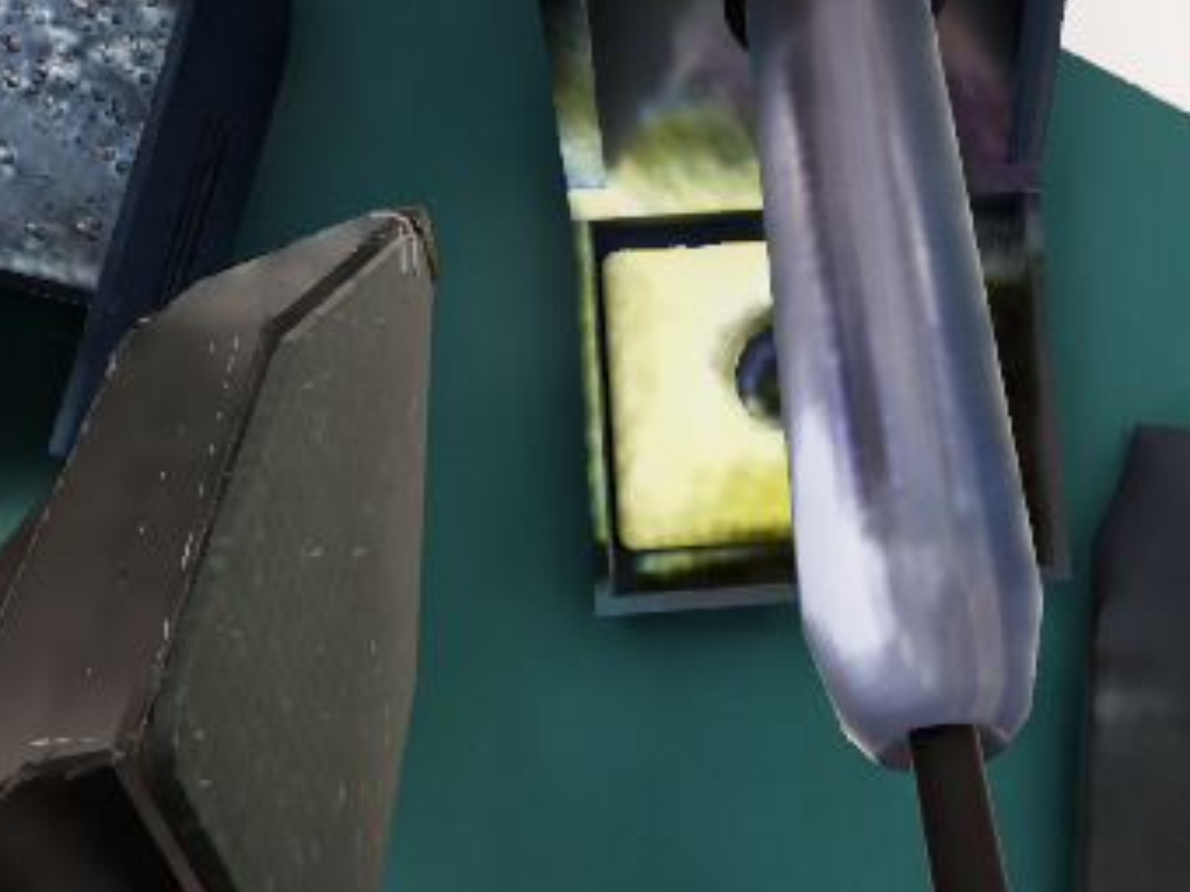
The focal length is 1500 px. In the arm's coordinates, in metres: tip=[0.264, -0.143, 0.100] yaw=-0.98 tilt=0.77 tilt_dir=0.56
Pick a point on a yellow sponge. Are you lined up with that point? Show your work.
Yellow sponge: at (684, 425)
Going straight down, the gripper lands at: (857, 208)
Error right in the picture ≈ -0.018 m
Error up in the picture ≈ -0.009 m
Picture right, in the arm's axes = (cos(yaw), sin(yaw)) = (cos(-0.98), sin(-0.98)) = (0.557, -0.830)
Picture up, in the arm's axes = (-sin(yaw), cos(yaw)) = (0.830, 0.557)
Move = error right * picture right + error up * picture up = -0.018 * (0.557, -0.830) + (-0.009) * (0.830, 0.557) = (-0.017, 0.010) m
Goal = tip + move = (0.264, -0.143) + (-0.017, 0.010) = (0.247, -0.133) m
Distance to move = sqrt((-0.017)^2 + 0.010^2) = 0.01972 m
Lined up (within 0.02 m)? 0.01972 < 0.02, so yes
